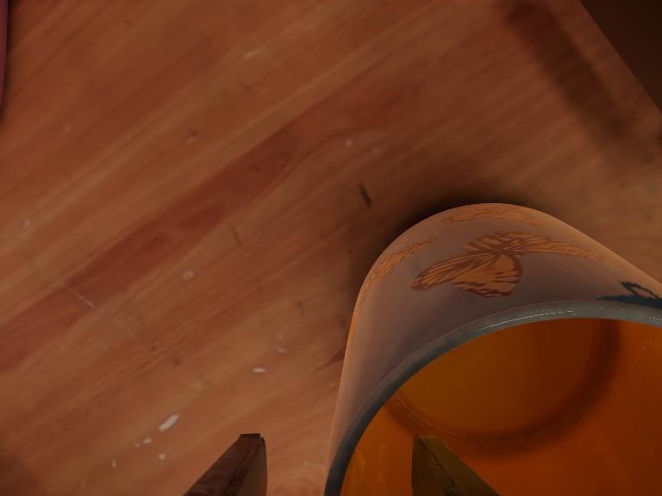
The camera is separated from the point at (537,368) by 8.6 in.
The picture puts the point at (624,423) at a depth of 7.7 in.
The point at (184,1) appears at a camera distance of 8.3 in.
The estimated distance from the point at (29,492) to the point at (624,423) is 8.1 in.
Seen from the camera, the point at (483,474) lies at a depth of 8.3 in.
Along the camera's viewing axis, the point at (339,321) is 9.0 in out.
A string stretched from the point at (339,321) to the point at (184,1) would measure 4.4 in.
